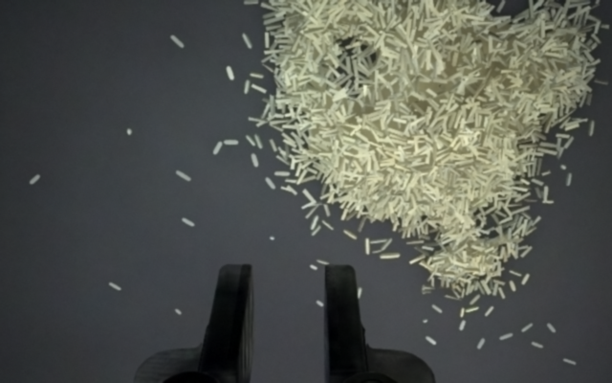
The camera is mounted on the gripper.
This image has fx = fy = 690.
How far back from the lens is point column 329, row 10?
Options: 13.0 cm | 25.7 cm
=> 25.7 cm
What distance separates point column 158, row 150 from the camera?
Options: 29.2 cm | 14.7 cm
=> 29.2 cm
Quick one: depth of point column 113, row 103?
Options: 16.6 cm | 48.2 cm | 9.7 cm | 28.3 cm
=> 28.3 cm
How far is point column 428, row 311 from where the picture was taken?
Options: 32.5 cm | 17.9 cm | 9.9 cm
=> 32.5 cm
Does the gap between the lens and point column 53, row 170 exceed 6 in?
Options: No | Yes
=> Yes
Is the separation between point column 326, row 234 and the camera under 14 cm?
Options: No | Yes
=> No
